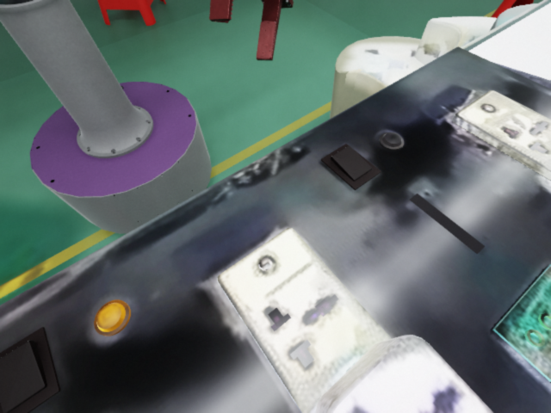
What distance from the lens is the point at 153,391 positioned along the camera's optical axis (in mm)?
114

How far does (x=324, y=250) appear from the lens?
0.478 feet

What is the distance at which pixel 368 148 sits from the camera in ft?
0.61

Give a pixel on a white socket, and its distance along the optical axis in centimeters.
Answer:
(496, 114), 19.1 centimeters

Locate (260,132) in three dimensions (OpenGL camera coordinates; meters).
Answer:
(-0.075, 0.368, -1.378)

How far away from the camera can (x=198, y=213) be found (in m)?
0.16

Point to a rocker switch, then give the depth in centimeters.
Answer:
(19, 366), 11.6 centimeters

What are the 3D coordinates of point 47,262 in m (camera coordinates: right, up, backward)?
(-0.856, -0.212, -1.035)

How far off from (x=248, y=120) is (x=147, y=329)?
139.2 cm

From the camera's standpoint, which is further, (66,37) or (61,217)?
(61,217)

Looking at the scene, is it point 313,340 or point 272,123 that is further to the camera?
point 272,123

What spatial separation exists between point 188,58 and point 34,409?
1953 mm

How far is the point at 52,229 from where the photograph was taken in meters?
1.11

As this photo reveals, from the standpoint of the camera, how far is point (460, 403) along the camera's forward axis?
0.08 m

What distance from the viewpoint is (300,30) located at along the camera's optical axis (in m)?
1.88

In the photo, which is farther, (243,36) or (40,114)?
(243,36)

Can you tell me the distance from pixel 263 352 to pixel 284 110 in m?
1.46

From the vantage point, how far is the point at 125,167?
0.88 meters

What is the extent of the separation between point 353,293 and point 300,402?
0.05m
